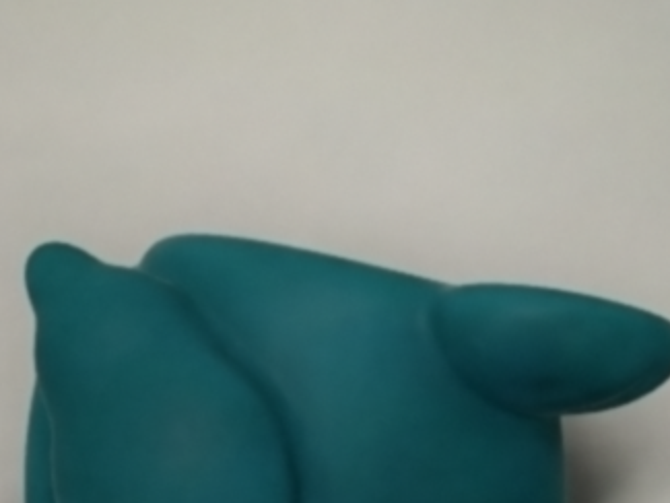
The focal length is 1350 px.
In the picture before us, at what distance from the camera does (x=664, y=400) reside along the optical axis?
166mm

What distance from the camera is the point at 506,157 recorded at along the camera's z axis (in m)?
0.18

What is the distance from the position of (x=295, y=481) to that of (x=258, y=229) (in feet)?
0.23

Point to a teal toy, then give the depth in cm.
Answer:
(363, 450), 11.3 cm

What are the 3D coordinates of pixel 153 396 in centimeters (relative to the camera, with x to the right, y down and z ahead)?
(-1.5, 1.2, 10.9)

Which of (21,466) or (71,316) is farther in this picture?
(21,466)

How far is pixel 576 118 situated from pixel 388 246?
3.3 cm

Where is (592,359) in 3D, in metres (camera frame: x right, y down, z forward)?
(0.021, 0.009, 0.111)

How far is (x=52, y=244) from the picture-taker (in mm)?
120

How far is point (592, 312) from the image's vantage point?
0.11 m

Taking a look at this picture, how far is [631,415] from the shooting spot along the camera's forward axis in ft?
0.54

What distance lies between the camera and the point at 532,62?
7.48 inches

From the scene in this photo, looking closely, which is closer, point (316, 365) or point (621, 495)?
point (316, 365)

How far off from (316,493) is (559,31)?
0.10 meters

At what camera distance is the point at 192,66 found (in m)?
0.19

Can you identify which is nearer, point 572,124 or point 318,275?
point 318,275

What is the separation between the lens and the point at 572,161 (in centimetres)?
18.2

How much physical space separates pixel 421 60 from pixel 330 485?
9.1 cm
